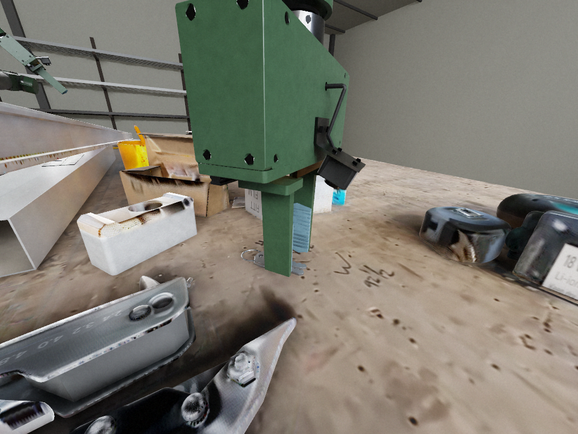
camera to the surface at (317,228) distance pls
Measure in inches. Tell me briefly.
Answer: Maybe 11.9 in.
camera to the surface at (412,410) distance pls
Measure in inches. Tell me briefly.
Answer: Maybe 4.3 in.
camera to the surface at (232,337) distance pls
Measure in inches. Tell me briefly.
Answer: Maybe 5.6 in.
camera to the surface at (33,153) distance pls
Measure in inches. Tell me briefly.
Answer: Maybe 7.6 in.
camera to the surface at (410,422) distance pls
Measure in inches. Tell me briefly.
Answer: Maybe 4.1 in.
